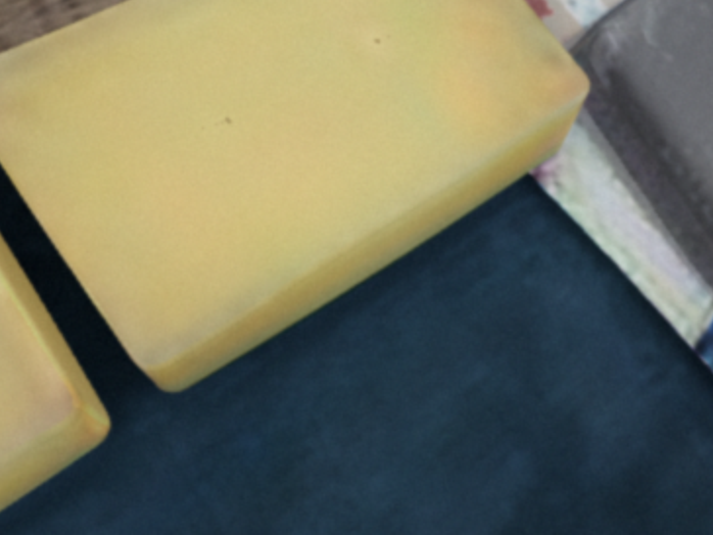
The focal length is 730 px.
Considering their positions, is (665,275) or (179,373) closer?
(179,373)

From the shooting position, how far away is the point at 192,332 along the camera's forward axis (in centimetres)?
13.1

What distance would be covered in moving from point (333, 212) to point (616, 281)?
80mm

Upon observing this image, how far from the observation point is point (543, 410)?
165 millimetres

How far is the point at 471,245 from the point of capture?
17.7 cm

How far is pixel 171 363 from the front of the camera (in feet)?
0.428

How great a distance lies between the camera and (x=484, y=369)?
167 mm

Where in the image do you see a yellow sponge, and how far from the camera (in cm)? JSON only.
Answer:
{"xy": [339, 79], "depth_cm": 14.6}

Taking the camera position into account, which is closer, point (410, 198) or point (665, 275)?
point (410, 198)

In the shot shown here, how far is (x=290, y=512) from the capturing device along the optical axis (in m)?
0.154

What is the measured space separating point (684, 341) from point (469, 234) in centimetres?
6.0

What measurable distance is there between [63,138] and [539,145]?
95 mm

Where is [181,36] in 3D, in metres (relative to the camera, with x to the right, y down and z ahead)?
(-0.033, -0.045, 0.147)

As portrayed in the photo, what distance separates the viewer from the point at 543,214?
0.181 metres

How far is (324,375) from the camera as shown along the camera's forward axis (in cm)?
16.4

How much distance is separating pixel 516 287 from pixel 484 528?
0.056 m

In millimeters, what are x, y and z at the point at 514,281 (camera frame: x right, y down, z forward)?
(39, 3, 175)
